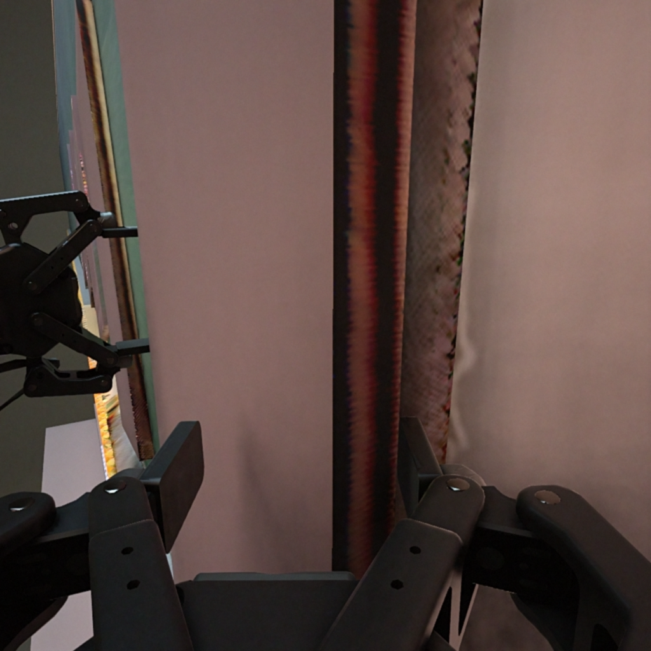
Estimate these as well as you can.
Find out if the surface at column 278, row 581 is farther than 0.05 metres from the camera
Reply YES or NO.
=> YES.
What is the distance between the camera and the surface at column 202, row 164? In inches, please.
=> 7.0 inches.
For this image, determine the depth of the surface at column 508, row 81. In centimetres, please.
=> 13.6 centimetres.
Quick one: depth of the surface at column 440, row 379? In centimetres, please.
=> 18.1 centimetres.
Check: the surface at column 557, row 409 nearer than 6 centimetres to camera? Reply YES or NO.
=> NO.
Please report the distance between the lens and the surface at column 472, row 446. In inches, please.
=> 6.6 inches.
